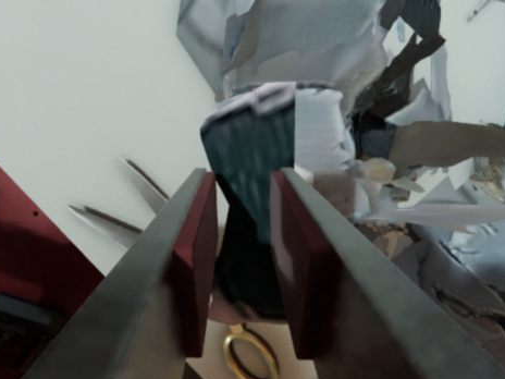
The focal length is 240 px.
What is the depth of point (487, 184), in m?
0.234
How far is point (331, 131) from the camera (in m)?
0.136
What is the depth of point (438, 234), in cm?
22.1
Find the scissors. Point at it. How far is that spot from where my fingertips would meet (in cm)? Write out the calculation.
Where the fingertips would meet: pixel (243, 205), depth: about 7.6 cm
Scissors: pixel (229, 361), depth: about 19.2 cm
Forward = object depth - fingertip depth = 19.2 - 7.6 = 11.6 cm
Right of the fingertips: about -0.6 cm
Down from the fingertips: about 13.1 cm
Total distance = sqrt(forward^2 + right^2 + down^2) = sqrt(11.6^2 + (-0.6)^2 + 13.1^2) = 17.5 cm
